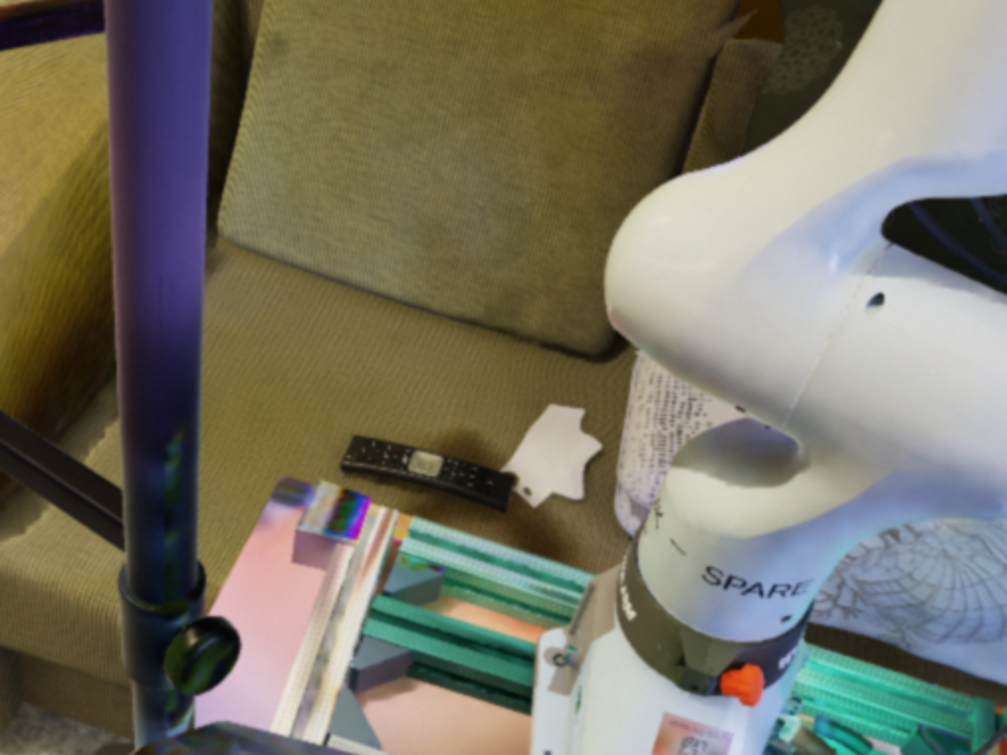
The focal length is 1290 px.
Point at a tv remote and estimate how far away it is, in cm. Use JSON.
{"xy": [447, 468], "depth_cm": 145.8}
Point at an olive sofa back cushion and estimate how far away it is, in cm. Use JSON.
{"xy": [546, 56], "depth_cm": 151.1}
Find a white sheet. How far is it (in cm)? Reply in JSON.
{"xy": [546, 460], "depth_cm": 151.9}
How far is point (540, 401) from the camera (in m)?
1.602
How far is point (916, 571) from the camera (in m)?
1.232
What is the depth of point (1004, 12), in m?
0.538
